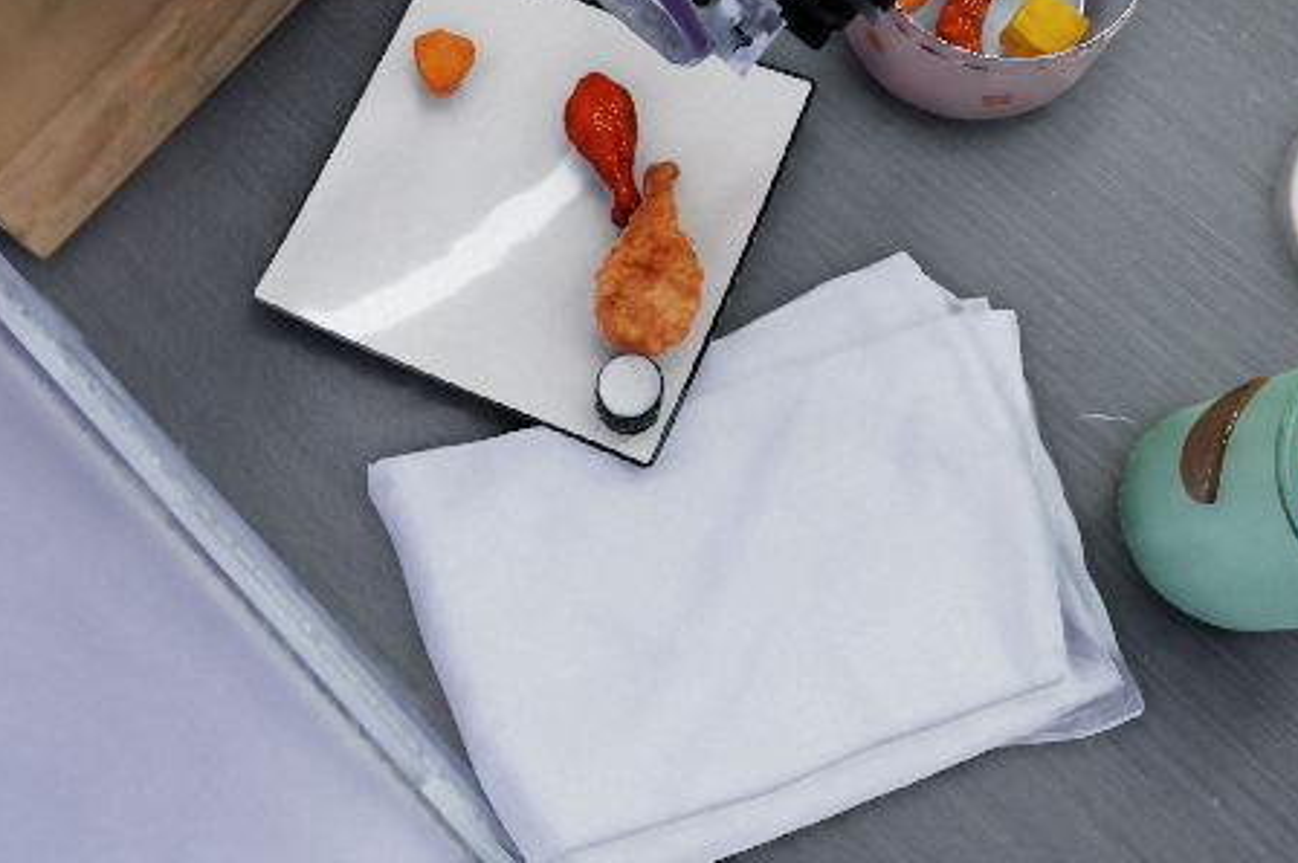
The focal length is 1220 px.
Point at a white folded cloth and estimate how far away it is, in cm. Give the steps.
Position in the image: (688, 609)
Edges: (437, 680), (1056, 472)
Size in pixels = sqrt((1056 - 437)^2 + (680 - 472)^2) = 653 px
Physical size: about 30.8 cm
Depth = focal length * physical size / size in pixels = 1220 * 30.8 / 653 = 57.5 cm
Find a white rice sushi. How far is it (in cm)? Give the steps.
Position in the image: (618, 389)
Edges: (628, 353), (628, 437)
Size in pixels = 437 - 353 = 84 px
Physical size: about 3.9 cm
Depth = focal length * physical size / size in pixels = 1220 * 3.9 / 84 = 56.6 cm
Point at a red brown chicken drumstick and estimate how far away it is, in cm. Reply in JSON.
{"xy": [604, 120], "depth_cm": 60.7}
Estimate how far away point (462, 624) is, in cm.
57.3
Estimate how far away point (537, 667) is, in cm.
56.5
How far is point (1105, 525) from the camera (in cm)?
58.0
